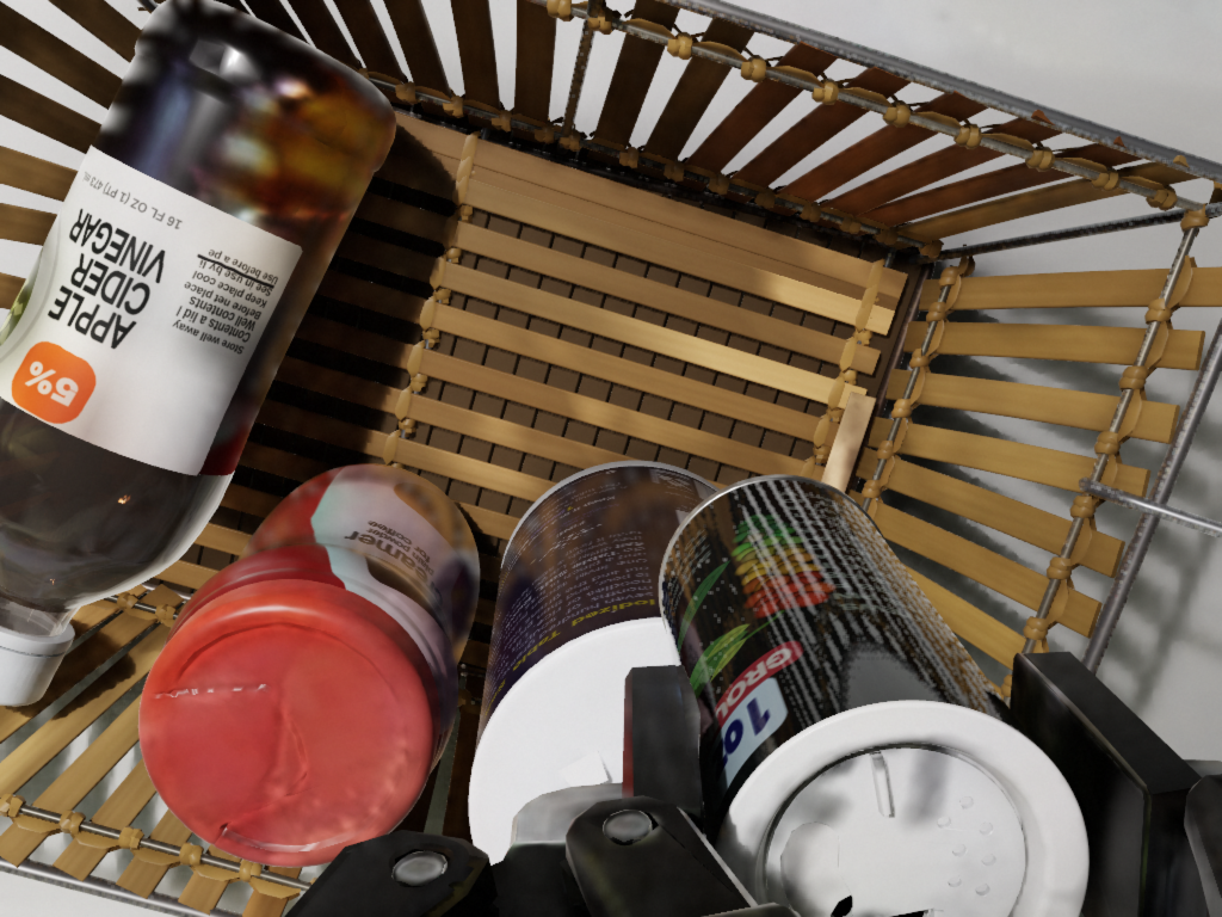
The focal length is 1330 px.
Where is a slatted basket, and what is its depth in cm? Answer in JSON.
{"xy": [470, 164], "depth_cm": 38.5}
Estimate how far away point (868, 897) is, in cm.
14.2
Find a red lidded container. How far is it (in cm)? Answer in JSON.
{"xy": [351, 539], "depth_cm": 32.9}
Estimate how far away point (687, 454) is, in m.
0.411
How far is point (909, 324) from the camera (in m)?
0.400
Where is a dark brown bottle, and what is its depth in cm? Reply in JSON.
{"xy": [113, 429], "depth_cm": 32.7}
